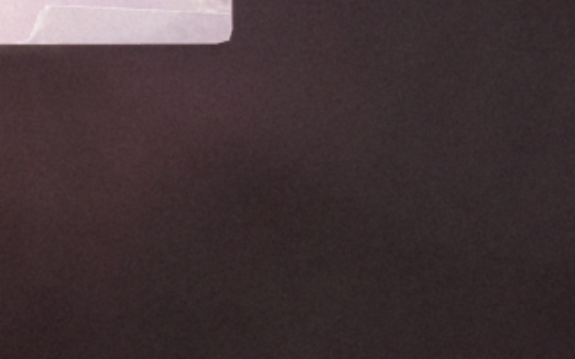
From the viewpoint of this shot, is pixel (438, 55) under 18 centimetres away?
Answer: Yes.
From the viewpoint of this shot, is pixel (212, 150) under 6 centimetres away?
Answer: No.
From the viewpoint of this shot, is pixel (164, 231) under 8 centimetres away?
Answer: No.
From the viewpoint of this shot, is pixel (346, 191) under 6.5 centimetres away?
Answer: No.
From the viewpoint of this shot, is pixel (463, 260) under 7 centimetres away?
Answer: No.
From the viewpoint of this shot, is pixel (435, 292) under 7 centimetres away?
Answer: No.
